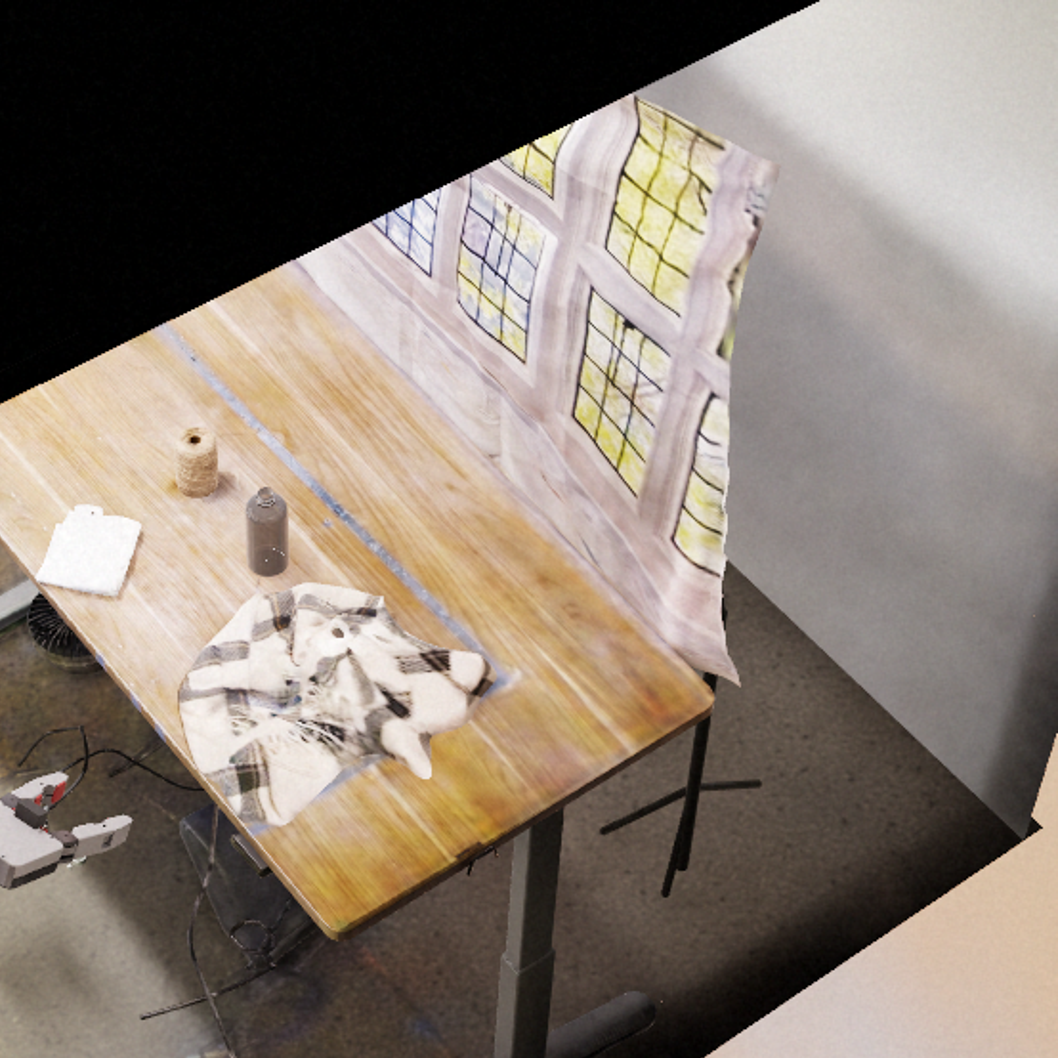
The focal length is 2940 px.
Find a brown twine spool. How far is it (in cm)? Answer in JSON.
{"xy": [201, 453], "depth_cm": 469.1}
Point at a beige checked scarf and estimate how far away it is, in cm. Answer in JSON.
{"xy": [289, 680], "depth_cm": 450.7}
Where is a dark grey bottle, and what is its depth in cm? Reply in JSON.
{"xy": [270, 539], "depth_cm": 458.9}
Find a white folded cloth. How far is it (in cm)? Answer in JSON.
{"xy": [100, 558], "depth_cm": 466.2}
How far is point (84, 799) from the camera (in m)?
5.45
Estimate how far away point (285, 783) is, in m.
4.39
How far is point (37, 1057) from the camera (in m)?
5.10
